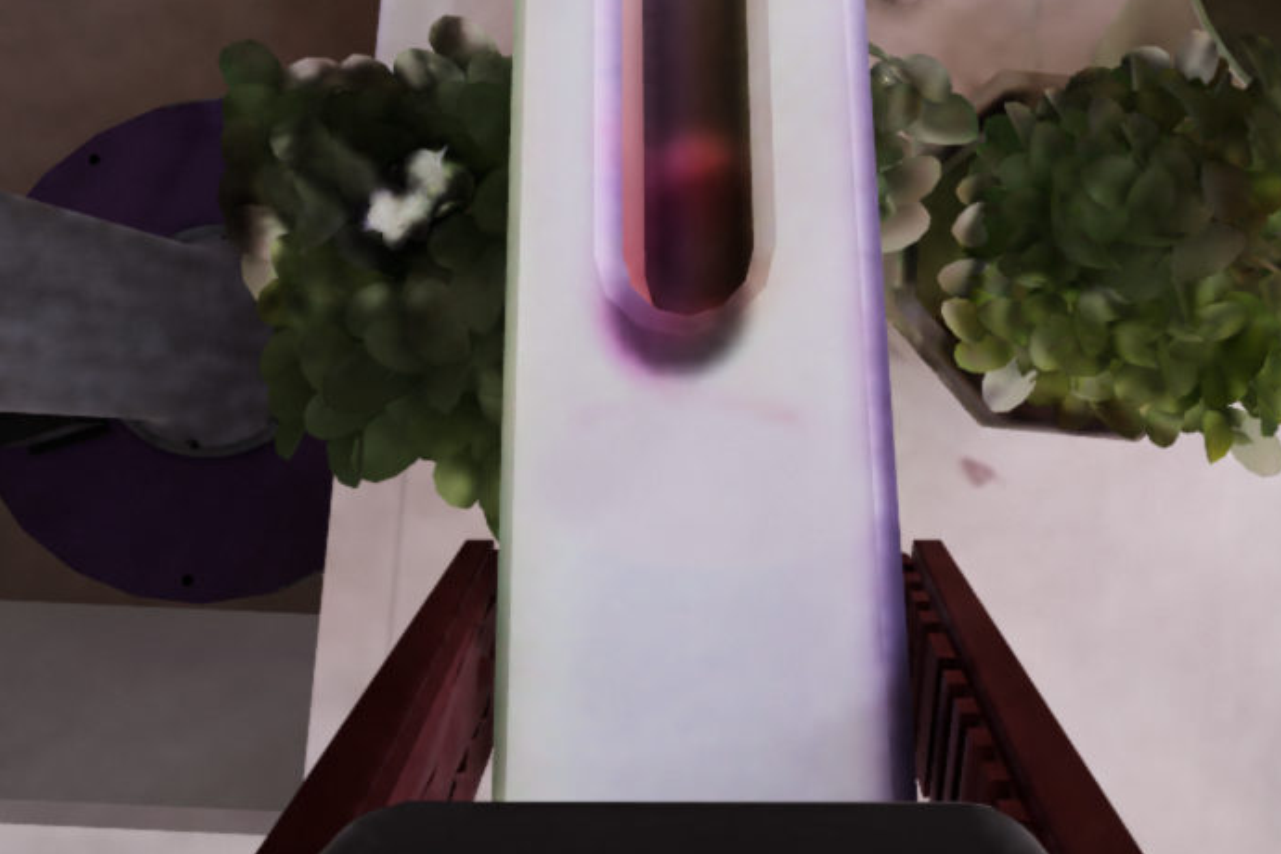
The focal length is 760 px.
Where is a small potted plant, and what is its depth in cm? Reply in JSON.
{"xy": [1144, 273], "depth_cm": 31.8}
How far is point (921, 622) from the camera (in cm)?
9.0
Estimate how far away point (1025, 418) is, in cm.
42.0
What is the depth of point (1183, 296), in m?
0.32
